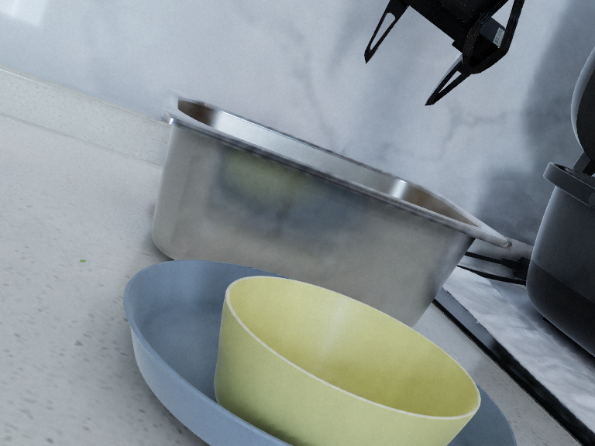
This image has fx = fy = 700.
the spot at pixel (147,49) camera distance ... 74 centimeters
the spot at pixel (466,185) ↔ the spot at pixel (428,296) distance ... 41 centimeters
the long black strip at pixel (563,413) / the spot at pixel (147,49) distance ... 53 centimeters
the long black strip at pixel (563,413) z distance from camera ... 49 centimeters
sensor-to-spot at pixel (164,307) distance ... 37 centimeters
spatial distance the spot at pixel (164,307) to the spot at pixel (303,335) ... 8 centimeters
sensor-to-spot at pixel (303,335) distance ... 35 centimeters
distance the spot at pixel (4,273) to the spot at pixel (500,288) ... 61 centimeters
